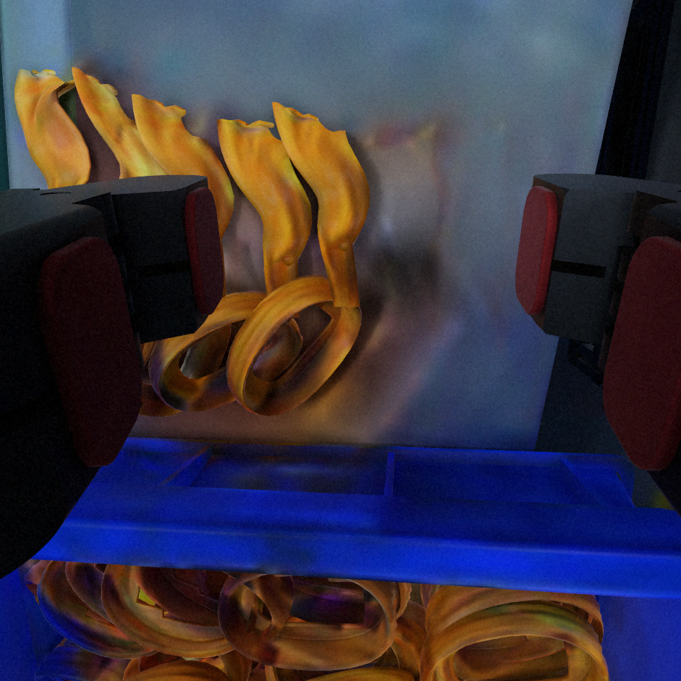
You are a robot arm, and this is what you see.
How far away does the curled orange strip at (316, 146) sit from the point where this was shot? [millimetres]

I'd say 284 mm.

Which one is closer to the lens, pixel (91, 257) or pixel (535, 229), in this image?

Pixel (91, 257), by the look of it.

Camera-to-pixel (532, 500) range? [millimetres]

That's 277 mm.

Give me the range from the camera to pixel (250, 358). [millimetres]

Roughly 272 mm from the viewpoint.

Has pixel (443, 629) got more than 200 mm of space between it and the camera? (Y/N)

Y

